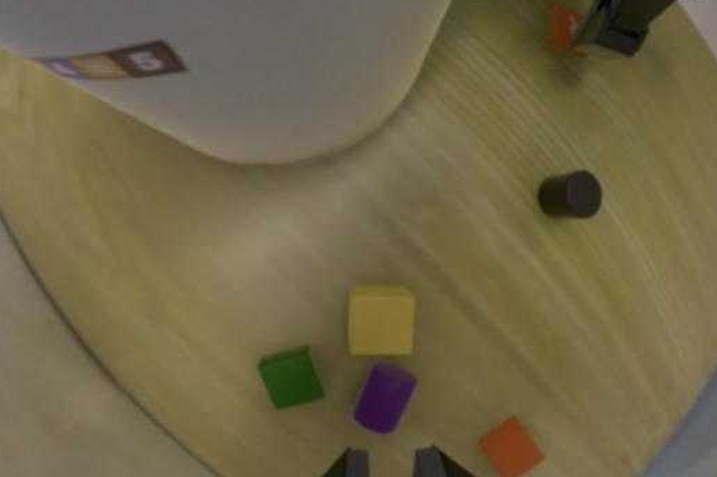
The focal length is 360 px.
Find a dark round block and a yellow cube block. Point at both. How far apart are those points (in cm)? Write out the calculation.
Dark round block: at (582, 191), depth ≈ 17.1 cm
Yellow cube block: at (371, 304), depth ≈ 17.1 cm
Offset in the image plane ≈ 13.1 cm
Depth offset = 17.1 − 17.1 = 0.0 cm
Total distance = √(offset in the image plane² + depth offset²) = √(13.1² + 0.0²) = 13.1 cm
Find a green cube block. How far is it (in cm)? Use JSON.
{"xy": [291, 385], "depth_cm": 18.6}
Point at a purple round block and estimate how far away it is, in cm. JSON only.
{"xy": [382, 397], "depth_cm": 17.6}
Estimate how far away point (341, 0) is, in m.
0.061
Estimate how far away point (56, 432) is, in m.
0.112
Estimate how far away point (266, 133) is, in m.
0.130
